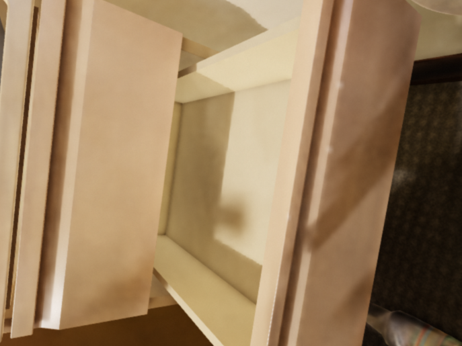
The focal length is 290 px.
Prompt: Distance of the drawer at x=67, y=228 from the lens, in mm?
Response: Estimated at 337 mm.

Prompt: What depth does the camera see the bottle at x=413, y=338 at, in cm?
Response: Approximately 55.8 cm.

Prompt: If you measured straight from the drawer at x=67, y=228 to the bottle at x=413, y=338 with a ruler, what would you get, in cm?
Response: I'd say 61.9 cm.

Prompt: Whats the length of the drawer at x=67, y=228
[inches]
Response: Roughly 15.1 in.

